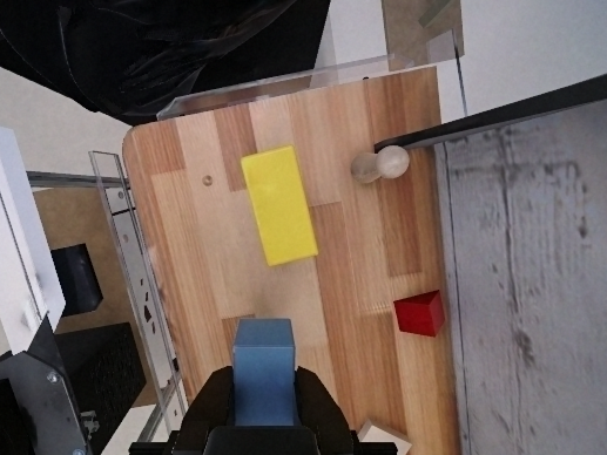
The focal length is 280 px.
Prompt: In the hand cam, gripper up or down to aim squarely at the bare wooden pawn?
Response: Nudge it up.

Prompt: what in-plane offset gets the end effector aligned with the yellow block seen at (278, 185) in the wrist cam view
Response: You'd go 0.7 cm right and 10.3 cm up.

Prompt: The red block seen at (423, 314): left or right of the hand?
Response: The answer is right.

Prompt: how far ahead of the gripper tips is the red block seen at (423, 314) along its axis
Response: 8.6 cm along the approach axis.

Prompt: How far must I translate sideways so my jaws align with the bare wooden pawn?
Response: From here, 7.6 cm right.

Prompt: Ignoring left-right and up-down, how far ahead of the fingers along the gripper's axis is the yellow block seen at (278, 185)?
Response: I'd say 1.8 cm.

